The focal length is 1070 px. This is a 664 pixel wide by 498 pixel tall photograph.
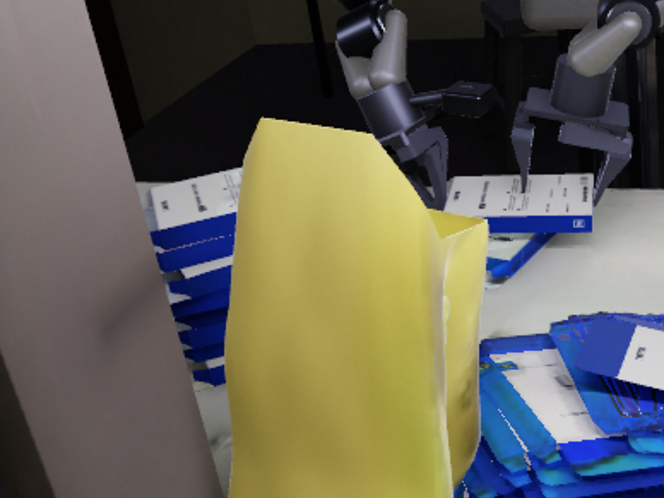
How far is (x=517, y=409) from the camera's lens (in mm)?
744

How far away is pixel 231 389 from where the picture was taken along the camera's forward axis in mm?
697

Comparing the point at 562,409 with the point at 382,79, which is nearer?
the point at 562,409

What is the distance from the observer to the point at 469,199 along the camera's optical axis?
3.629 ft

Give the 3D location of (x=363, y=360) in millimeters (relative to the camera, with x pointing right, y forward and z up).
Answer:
(18, 621, -65)

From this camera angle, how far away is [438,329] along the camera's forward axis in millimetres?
617

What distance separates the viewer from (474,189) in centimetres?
112.7

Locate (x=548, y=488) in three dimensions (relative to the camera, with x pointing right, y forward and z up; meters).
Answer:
(0.137, 0.668, -0.153)

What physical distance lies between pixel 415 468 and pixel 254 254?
6.27 inches

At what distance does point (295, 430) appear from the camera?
0.67 meters

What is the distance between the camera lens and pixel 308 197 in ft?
2.03

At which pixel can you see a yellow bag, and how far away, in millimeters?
(360, 262), 602 millimeters

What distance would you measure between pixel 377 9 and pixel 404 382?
22.44 inches

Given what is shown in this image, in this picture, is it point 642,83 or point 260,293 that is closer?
point 260,293

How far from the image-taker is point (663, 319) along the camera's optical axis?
0.86 meters

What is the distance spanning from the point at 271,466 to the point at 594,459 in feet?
0.69

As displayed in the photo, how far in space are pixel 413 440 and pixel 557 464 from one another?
0.391 ft
